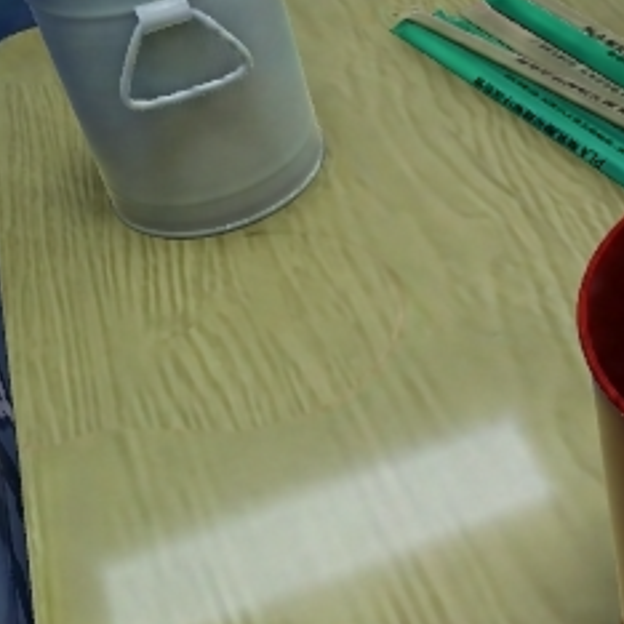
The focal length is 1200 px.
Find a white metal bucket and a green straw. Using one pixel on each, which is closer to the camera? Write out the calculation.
White metal bucket: at (174, 57), depth ≈ 43.0 cm
Green straw: at (518, 97), depth ≈ 50.5 cm
Compare the depths: 43.0 < 50.5
Closer to the camera: white metal bucket
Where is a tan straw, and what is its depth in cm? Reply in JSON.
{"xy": [569, 17], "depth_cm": 54.4}
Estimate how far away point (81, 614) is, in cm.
35.8
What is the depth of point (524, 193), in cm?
46.6
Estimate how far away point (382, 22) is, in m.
0.59
